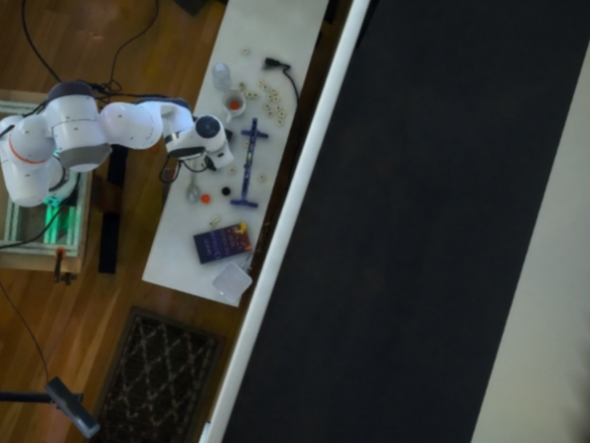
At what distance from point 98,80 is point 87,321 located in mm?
1110

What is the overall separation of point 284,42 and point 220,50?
245 millimetres

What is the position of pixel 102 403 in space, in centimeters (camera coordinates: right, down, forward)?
(-85.9, 81.5, 274.1)

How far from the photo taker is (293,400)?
281.3 centimetres

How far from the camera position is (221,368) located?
2.80m

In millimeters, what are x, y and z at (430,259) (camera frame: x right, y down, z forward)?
(648, 183, 2919)

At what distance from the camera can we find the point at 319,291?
2.86 metres

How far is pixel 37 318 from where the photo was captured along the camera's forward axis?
9.028 ft

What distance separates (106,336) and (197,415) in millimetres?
544

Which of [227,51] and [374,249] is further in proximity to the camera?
[374,249]

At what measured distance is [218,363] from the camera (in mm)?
2796

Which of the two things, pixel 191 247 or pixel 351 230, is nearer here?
pixel 191 247

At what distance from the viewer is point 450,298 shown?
9.551 feet

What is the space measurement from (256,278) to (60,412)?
41.43 inches

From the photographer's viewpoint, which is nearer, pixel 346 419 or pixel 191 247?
pixel 191 247

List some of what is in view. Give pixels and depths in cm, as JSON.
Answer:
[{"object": "black power cord", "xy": [275, 64], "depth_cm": 228.6}, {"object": "blue gameboard", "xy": [243, 203], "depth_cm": 218.2}, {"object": "clear plastic water bottle", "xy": [223, 84], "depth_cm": 219.6}, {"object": "white router box", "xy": [235, 277], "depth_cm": 202.1}, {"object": "book", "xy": [213, 241], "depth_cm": 220.0}]

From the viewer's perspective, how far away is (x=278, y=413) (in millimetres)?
2802

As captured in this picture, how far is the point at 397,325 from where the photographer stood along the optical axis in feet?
9.45
